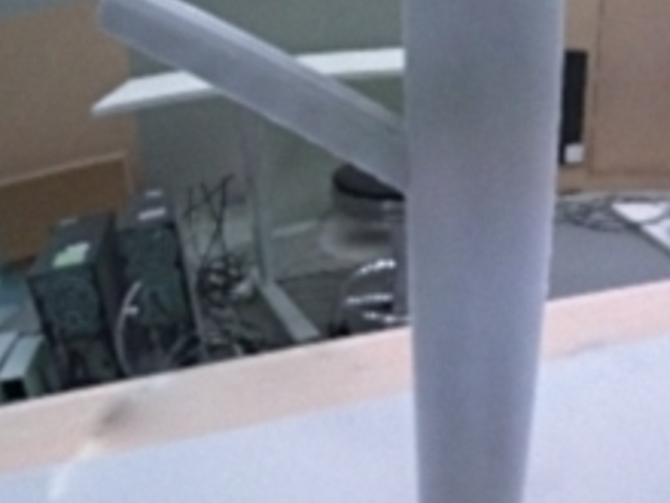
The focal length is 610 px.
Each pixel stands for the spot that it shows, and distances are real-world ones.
Operator: How far would I have to move to get from the spot at pixel (x=479, y=355) to the spot at pixel (x=165, y=47) in a straight line? Write numbers in words.
Robot: fifty-seven millimetres
Operator: how much further back is the computer at pixel (x=150, y=254) compared to the spot at pixel (x=510, y=102)
Write numbers in words.
Robot: one thousand three hundred thirty-seven millimetres
Operator: How far away from the viewer does the spot at pixel (x=464, y=431) sit? Write numbers in words.
Robot: eighty-two millimetres
Operator: Calculate the distance from the spot at pixel (x=440, y=135) to the computer at pixel (x=150, y=254). Write numbers in words.
Robot: one thousand four hundred six millimetres
